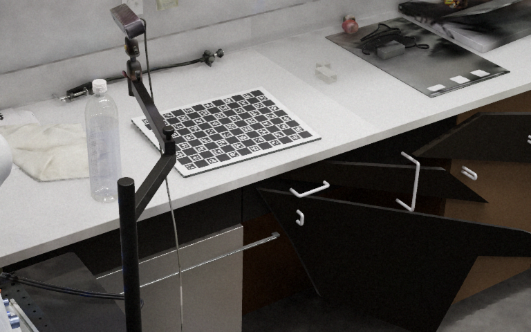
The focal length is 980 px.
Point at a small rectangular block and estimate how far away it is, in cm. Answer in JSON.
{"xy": [383, 51], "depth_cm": 292.3}
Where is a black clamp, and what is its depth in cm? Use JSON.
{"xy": [208, 54], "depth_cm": 285.6}
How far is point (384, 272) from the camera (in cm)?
284.9
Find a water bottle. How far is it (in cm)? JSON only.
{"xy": [104, 169], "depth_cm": 217.5}
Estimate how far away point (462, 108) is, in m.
2.709
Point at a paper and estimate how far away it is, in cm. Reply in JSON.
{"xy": [21, 116], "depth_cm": 257.1}
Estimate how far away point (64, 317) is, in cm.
186.6
